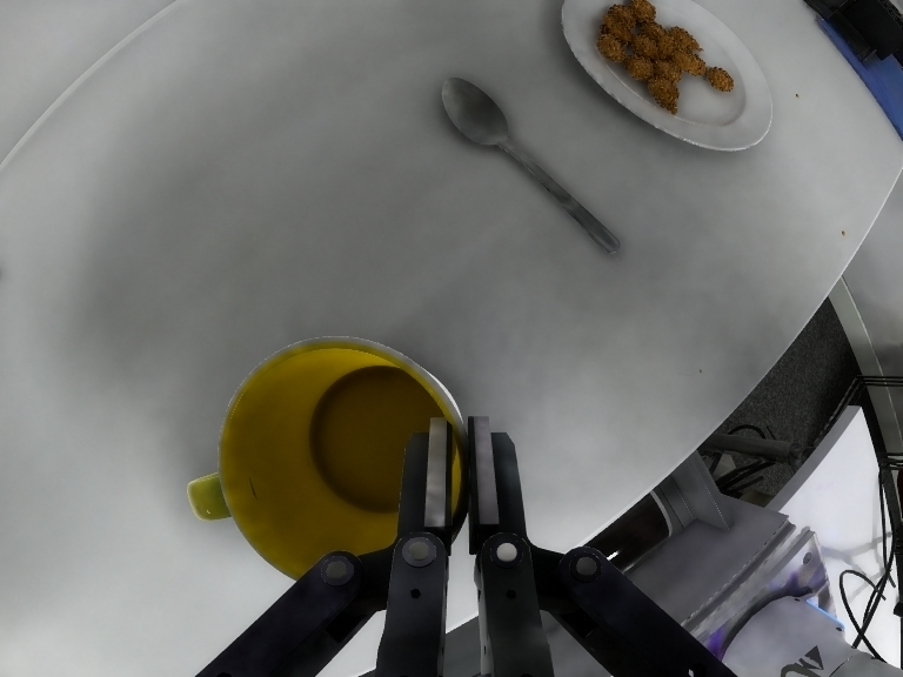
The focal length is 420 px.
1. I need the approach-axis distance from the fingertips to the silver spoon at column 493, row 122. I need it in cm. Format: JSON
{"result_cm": 19.4}
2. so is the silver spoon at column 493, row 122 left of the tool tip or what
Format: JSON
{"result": false}
